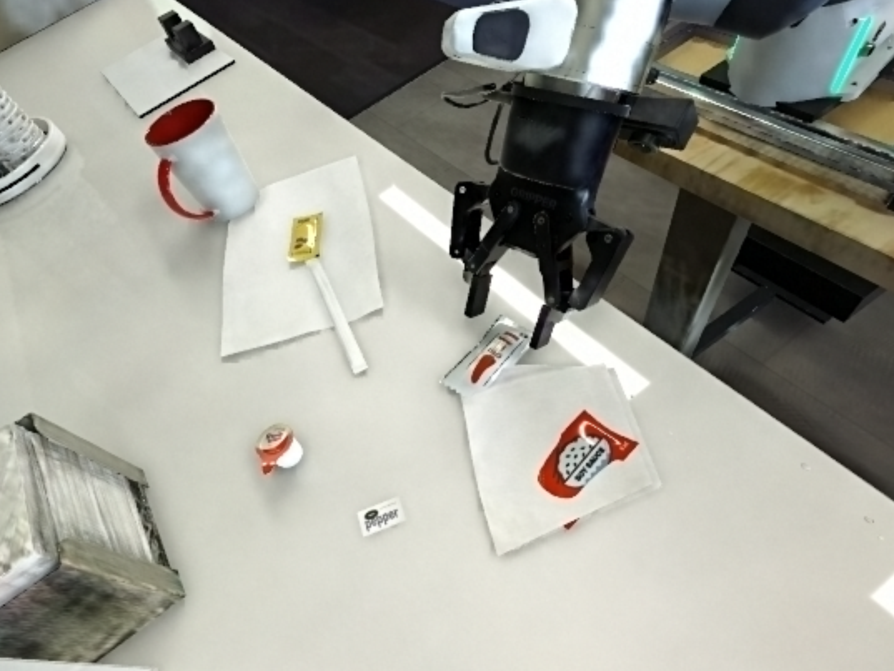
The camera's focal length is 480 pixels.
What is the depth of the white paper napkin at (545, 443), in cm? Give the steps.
Real size ~ 12.9 cm
Endpoints: (474, 473), (630, 409)
Apparent size = sqrt((630 - 474)**2 + (473 - 409)**2) = 169 px
Distance = focal length * real size / apparent size = 480 * 12.9 / 169 = 36.6 cm
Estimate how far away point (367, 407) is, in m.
0.427
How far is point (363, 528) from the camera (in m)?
0.369
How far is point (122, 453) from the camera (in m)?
0.466
